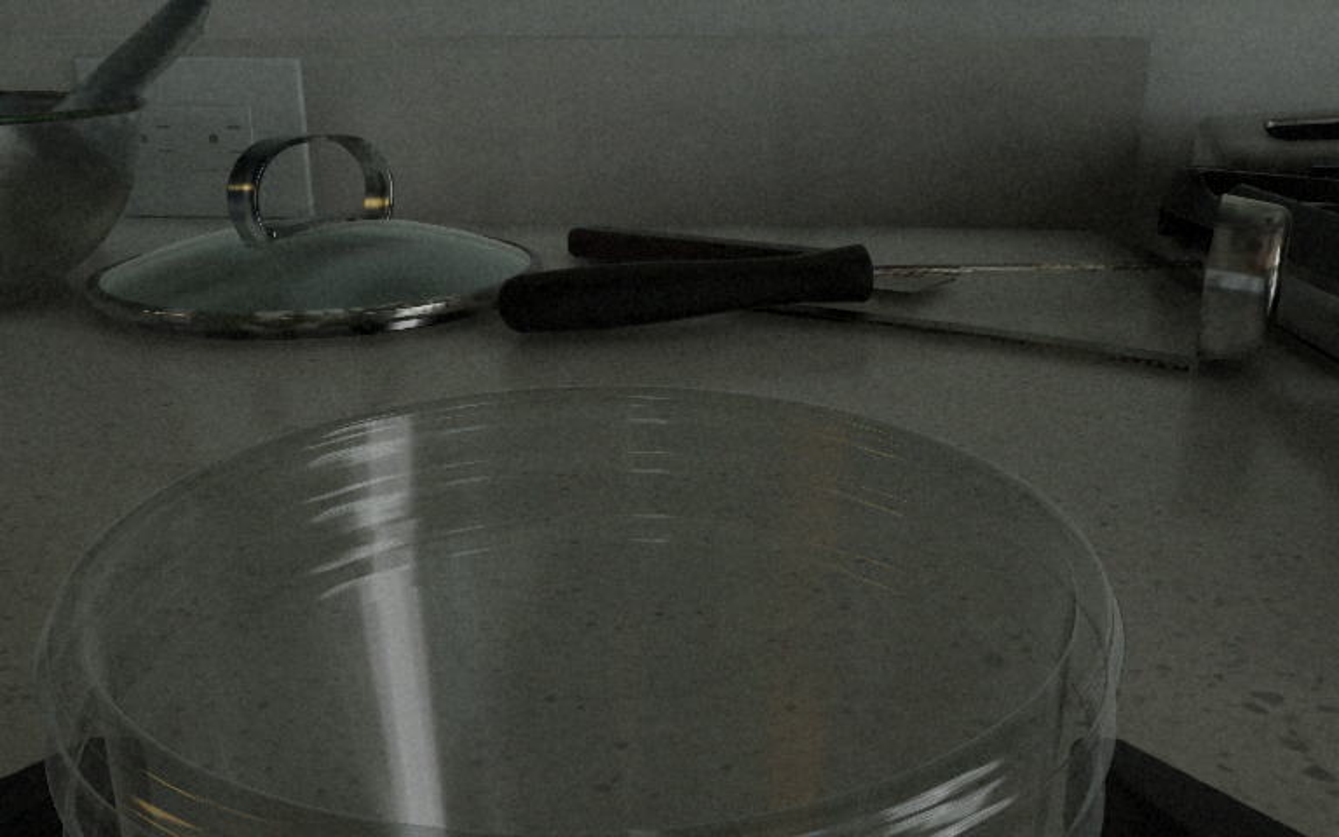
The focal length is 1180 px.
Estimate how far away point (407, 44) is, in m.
0.614
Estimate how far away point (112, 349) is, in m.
0.392
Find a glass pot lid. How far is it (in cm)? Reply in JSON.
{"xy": [386, 281], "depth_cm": 42.1}
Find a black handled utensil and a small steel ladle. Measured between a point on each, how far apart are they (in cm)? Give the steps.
Black handled utensil: pixel (708, 292), depth ≈ 41.3 cm
Small steel ladle: pixel (1231, 297), depth ≈ 34.9 cm
Difference across the image ≈ 15.3 cm
Depth difference = 41.3 − 34.9 = 6.4 cm
Distance = √(difference across the image² + depth difference²) = √(15.3² + 6.4²) = 16.6 cm
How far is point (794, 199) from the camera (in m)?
0.626
